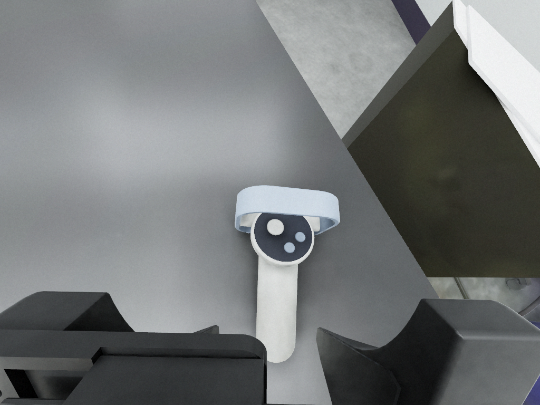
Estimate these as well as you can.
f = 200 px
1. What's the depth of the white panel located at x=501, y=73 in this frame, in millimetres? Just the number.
469
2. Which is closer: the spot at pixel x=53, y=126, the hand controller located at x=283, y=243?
hand controller located at x=283, y=243
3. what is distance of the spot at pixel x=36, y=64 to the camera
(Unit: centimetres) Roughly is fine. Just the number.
24
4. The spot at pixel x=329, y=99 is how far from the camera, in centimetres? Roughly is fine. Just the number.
140
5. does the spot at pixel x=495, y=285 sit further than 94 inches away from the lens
No.
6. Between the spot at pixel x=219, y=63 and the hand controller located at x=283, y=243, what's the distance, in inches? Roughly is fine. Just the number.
11
